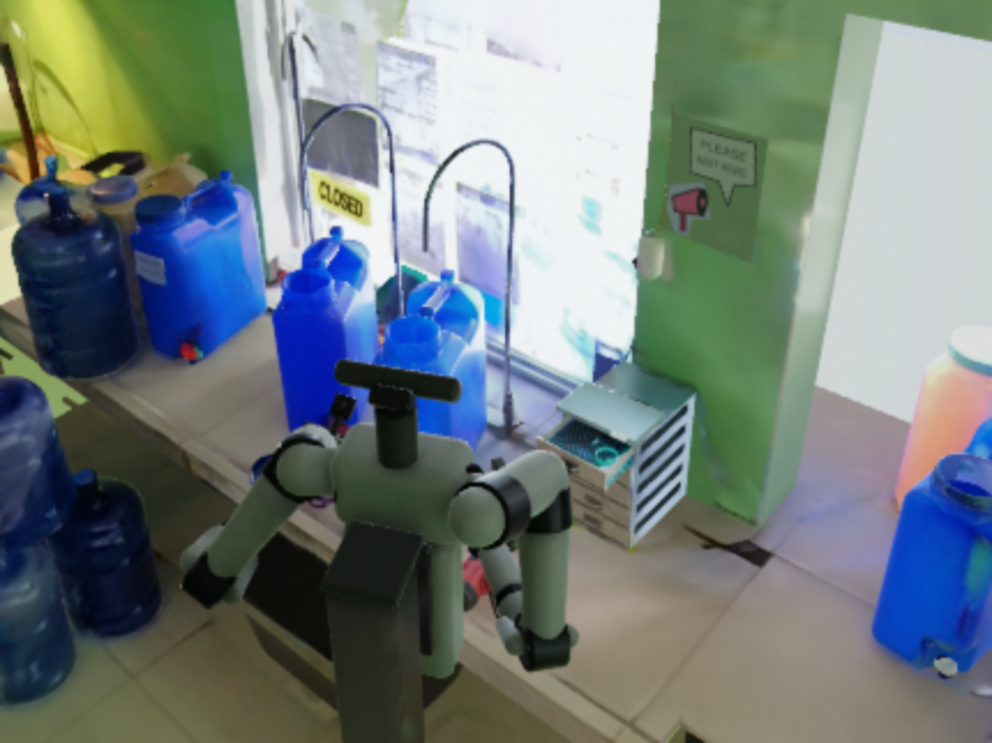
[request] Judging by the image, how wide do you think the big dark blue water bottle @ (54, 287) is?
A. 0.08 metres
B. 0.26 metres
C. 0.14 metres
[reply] B
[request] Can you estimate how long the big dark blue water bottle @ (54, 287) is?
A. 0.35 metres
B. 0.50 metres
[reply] B
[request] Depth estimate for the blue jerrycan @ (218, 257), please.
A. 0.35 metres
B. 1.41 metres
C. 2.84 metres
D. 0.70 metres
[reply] C
